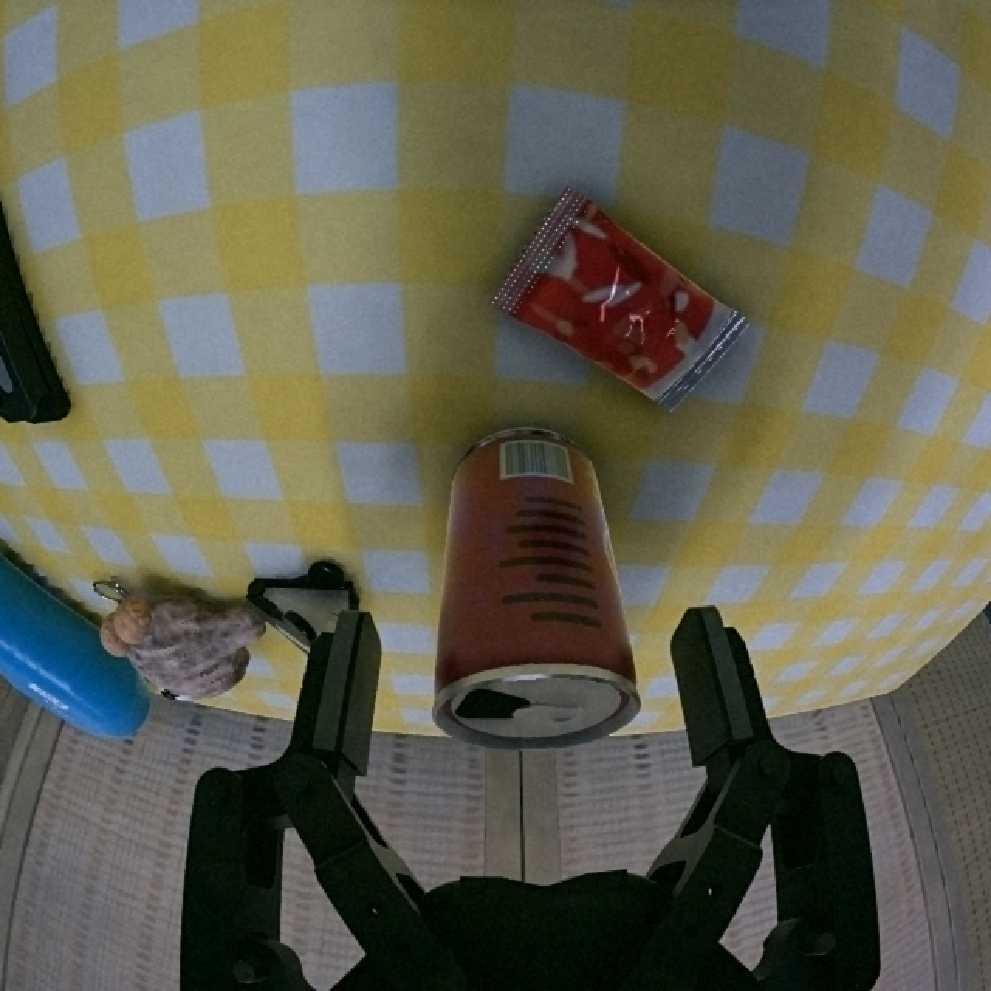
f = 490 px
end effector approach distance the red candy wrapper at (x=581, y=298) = 4.4cm
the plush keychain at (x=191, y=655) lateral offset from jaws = left: 16.1cm
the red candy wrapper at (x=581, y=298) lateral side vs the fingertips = right
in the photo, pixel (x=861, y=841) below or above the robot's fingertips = below
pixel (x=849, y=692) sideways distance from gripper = right: 31.9cm
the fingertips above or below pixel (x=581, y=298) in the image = below
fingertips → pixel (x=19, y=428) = 24.0cm
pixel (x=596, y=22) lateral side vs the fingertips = right
